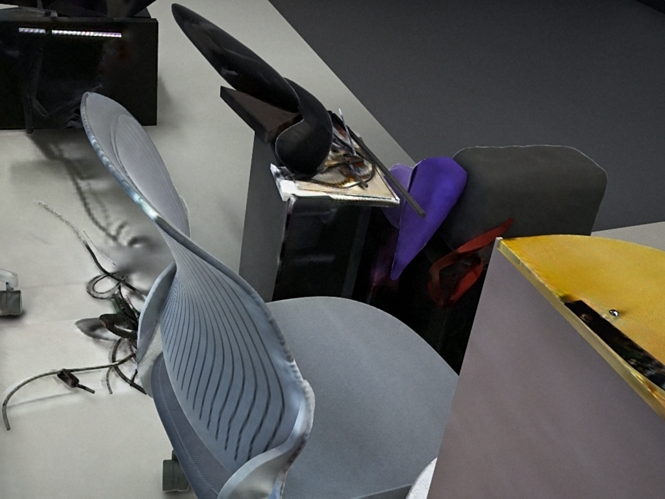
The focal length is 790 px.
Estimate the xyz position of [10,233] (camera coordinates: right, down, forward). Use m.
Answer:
(-0.942, -0.047, 2.299)

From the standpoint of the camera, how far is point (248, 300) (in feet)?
2.573

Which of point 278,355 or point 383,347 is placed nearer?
point 278,355

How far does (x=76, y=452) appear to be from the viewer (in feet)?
5.406

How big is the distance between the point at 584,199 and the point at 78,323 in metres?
1.263

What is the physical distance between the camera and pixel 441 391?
1.256 m

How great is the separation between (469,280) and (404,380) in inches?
18.85

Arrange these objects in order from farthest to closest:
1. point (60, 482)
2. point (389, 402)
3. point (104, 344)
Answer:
point (104, 344) → point (60, 482) → point (389, 402)

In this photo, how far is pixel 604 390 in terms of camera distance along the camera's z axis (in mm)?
549

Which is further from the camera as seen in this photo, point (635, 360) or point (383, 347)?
point (383, 347)

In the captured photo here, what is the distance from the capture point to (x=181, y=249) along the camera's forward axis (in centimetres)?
82.8

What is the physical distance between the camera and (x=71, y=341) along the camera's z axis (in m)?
1.938

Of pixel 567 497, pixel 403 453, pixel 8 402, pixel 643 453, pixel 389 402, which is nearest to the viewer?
pixel 643 453

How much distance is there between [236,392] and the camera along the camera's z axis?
3.177 feet

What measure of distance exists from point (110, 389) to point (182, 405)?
0.783 m

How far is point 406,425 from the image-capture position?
3.824 feet

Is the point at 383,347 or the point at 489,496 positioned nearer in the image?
the point at 489,496

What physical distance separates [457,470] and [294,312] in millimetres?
657

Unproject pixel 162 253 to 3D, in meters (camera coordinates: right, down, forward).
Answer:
(-0.500, 0.012, 2.318)

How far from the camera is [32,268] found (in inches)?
85.51

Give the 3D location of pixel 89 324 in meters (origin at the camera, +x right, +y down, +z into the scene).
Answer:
(-0.617, 0.191, 2.002)

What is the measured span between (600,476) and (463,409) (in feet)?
0.602

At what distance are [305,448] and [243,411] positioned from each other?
0.172m
